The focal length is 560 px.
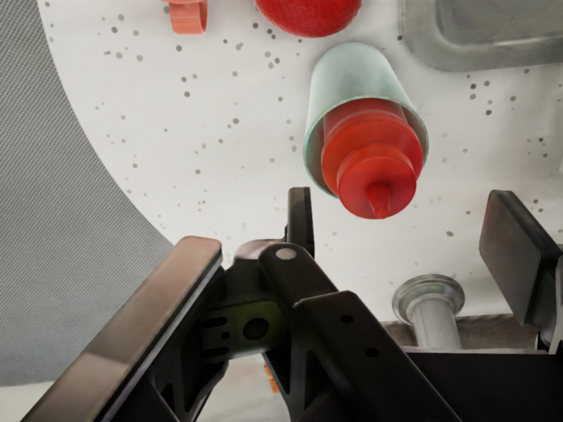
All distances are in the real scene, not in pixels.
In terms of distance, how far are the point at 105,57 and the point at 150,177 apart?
0.225 ft

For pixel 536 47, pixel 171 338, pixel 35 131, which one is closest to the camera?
pixel 171 338

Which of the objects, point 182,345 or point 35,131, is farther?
point 35,131

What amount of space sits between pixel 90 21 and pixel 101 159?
0.241 ft

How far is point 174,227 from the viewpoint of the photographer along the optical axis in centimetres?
32.6

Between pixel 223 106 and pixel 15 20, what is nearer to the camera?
pixel 223 106

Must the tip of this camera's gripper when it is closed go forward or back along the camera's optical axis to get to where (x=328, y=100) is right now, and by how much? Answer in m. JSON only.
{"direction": "forward", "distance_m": 0.040}

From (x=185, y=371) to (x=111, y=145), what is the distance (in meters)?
0.206

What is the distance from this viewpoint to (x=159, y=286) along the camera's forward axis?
0.105m

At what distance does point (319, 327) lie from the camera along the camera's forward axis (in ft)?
0.313

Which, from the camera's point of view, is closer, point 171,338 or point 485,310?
point 171,338

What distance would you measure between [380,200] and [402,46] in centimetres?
10.6

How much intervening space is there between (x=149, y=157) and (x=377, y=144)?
14.6 cm

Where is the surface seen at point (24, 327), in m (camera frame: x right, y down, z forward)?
(-0.236, 0.107, 0.518)

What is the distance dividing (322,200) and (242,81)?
8.2 cm

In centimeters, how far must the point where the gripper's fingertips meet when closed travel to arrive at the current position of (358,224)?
15.1

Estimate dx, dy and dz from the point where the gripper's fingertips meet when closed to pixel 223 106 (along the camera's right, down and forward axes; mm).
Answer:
(-63, -52, 108)

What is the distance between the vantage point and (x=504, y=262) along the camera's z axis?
0.152 meters

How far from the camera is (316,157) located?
0.237 m

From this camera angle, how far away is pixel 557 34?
25.3cm

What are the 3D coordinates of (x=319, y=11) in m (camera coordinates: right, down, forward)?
(0.015, -0.076, 0.216)

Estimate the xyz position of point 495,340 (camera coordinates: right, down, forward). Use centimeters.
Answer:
(13.4, 8.2, 35.5)

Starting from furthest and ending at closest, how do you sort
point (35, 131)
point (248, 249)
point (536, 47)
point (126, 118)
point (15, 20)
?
point (35, 131) > point (15, 20) > point (126, 118) > point (536, 47) > point (248, 249)

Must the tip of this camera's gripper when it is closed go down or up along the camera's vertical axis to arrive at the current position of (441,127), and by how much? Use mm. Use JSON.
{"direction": "up", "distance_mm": 42}

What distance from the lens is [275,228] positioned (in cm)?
32.5

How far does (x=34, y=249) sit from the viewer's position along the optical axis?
1.522 feet

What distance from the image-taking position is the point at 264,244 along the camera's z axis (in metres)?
0.139
